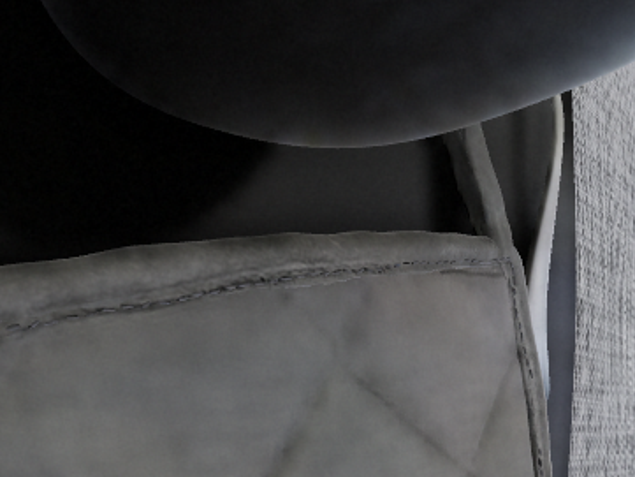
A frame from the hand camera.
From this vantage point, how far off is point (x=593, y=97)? 24.7 centimeters.
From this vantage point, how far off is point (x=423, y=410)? 13.0 centimeters.
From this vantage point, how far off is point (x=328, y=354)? 11.6 centimeters.
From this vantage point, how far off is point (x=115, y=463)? 8.3 centimeters.
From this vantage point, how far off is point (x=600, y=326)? 21.7 centimeters.
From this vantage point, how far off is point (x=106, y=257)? 9.0 centimeters.
